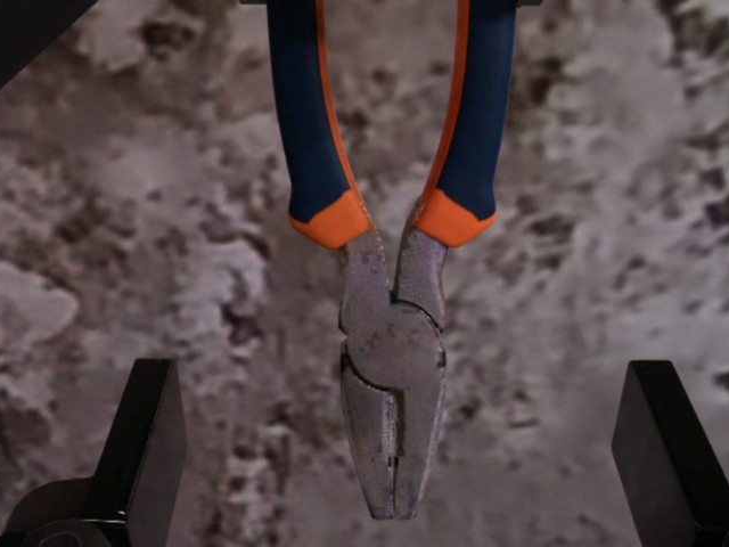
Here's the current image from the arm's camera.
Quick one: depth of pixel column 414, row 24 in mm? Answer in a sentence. Its depth is about 339mm.
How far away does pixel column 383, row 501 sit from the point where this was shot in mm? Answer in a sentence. That's 237mm.
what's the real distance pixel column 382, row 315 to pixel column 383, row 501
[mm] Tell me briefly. ~51mm
